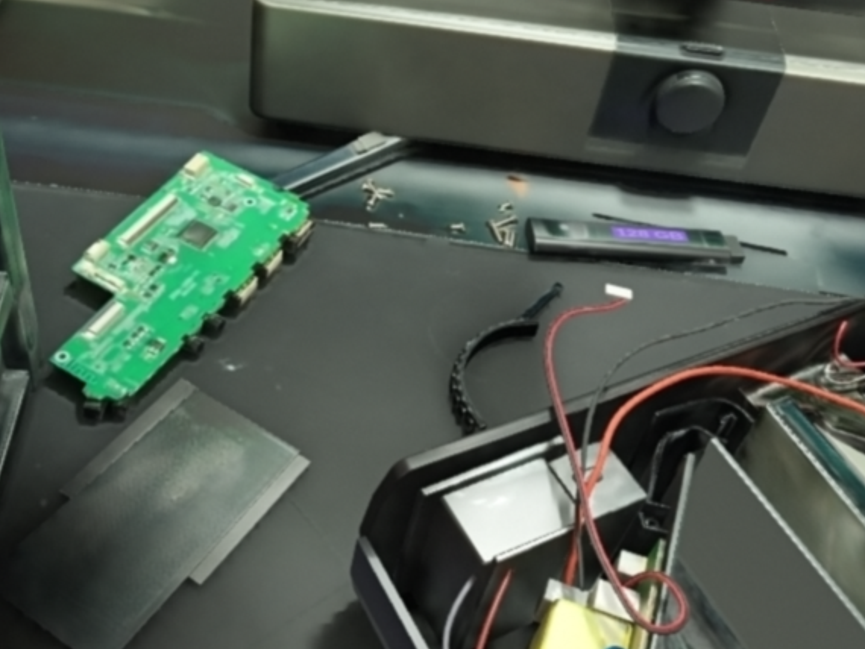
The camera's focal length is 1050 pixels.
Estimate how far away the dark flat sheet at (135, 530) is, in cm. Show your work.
Physical size ≈ 9.8 cm
Edge pixels: (46, 630), (240, 415)
Size in the image = √((240 - 46)² + (630 - 415)²) = 290 px
Depth = focal length · physical size / size in the image = 1050 · 9.8 / 290 = 35.5 cm
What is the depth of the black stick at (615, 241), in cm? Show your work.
Physical size ≈ 9.5 cm
Edge pixels: (525, 235), (743, 251)
Size in the image = √((743 - 525)² + (251 - 235)²) = 219 px
Depth = focal length · physical size / size in the image = 1050 · 9.5 / 219 = 45.5 cm
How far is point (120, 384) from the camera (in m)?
0.362
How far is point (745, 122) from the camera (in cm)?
44.6
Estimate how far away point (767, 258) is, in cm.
45.5
